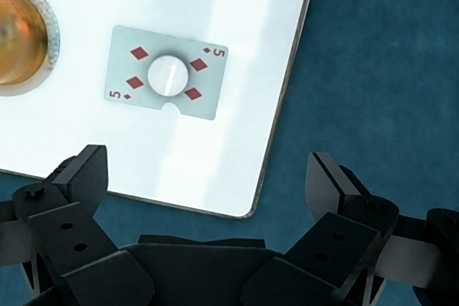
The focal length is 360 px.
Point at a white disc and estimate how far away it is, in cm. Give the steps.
Position in the image: (167, 79)
Edge pixels: (147, 75), (188, 75)
Size in pixels = 188 − 147 = 41 px
Actual size ≈ 2.9 cm
Depth = focal length × actual size / size in pixels = 360 × 2.9 / 41 = 25.5 cm
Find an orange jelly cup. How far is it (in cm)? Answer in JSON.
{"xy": [17, 56], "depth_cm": 23.2}
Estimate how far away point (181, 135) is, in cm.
27.3
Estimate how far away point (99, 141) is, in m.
0.28
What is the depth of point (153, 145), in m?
0.28
